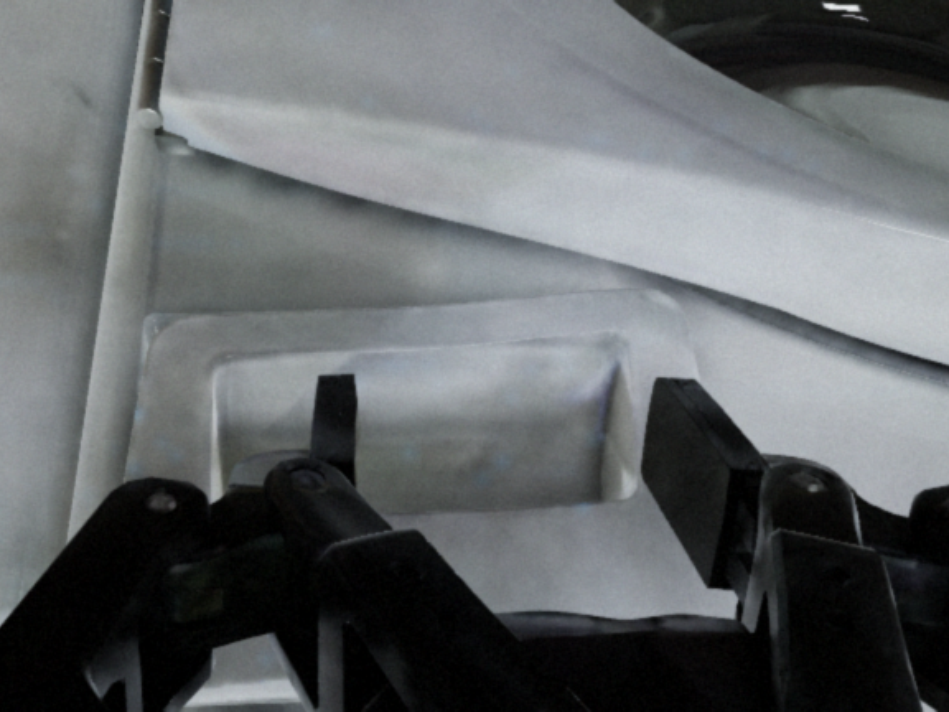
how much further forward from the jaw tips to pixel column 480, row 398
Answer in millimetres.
approximately 56 millimetres
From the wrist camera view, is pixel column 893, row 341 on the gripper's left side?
no
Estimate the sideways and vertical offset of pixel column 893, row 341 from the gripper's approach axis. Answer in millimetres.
right: 118 millimetres and down: 10 millimetres
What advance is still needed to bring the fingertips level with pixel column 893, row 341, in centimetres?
approximately 6 centimetres
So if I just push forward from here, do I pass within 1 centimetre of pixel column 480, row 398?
no
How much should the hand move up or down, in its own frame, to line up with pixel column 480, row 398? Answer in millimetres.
down: 22 millimetres
